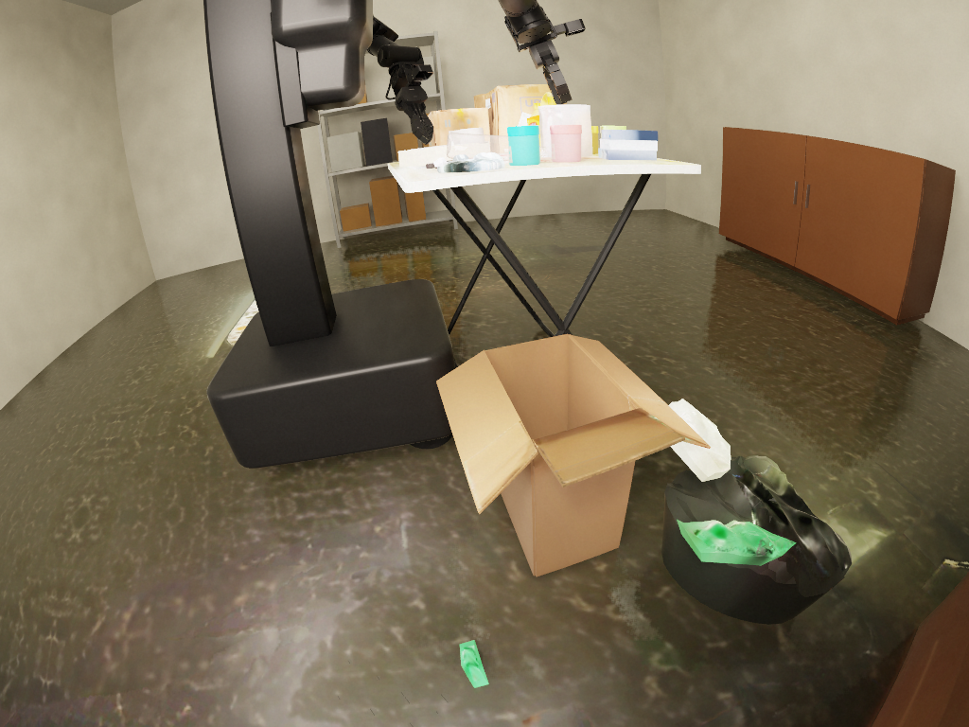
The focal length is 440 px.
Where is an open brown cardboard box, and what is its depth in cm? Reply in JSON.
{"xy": [574, 423], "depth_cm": 98.5}
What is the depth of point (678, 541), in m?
0.695
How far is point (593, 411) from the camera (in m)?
0.864
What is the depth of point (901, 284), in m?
1.446
